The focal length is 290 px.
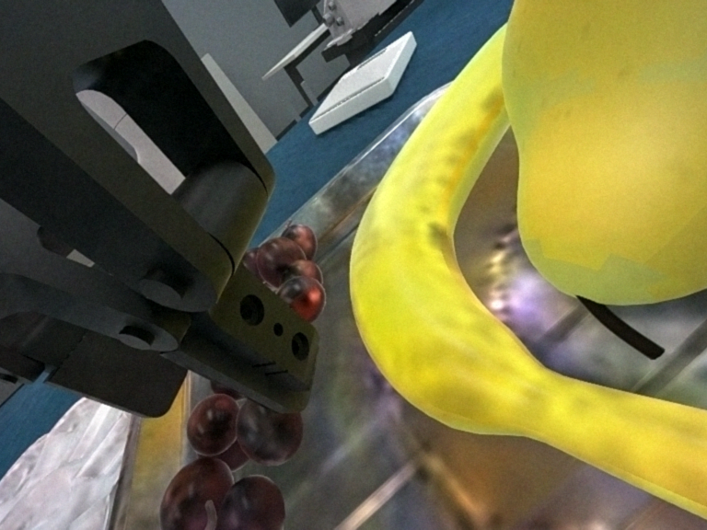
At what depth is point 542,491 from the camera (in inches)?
2.47

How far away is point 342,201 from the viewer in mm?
182

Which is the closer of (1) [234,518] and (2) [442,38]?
(1) [234,518]

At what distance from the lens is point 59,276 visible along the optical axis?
38 millimetres

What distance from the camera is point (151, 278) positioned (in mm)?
30

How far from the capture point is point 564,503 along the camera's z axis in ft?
0.188

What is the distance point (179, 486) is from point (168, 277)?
74mm

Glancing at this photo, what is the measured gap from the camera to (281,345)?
6.3 centimetres

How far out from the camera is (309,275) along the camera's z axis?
0.114m

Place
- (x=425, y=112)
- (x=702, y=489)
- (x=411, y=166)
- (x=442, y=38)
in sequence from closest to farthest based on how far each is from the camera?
(x=702, y=489)
(x=411, y=166)
(x=425, y=112)
(x=442, y=38)

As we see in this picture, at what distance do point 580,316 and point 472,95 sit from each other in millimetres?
89

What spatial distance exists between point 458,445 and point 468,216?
8.4 centimetres

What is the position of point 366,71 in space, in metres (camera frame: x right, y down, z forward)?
(0.013, -0.216, 0.330)

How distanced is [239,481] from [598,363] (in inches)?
3.72

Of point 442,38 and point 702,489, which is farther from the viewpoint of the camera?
point 442,38

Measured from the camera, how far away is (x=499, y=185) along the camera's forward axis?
12.6 cm

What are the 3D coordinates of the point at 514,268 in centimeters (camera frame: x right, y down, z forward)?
(5.1, 0.1, 9.8)
